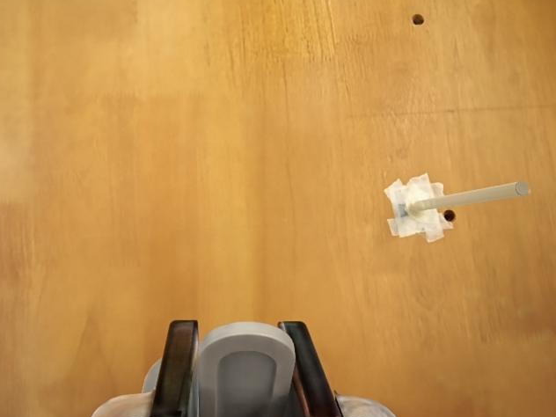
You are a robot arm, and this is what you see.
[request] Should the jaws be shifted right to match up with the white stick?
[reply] yes
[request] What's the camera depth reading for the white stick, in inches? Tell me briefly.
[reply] The camera is 9.7 inches from the white stick.
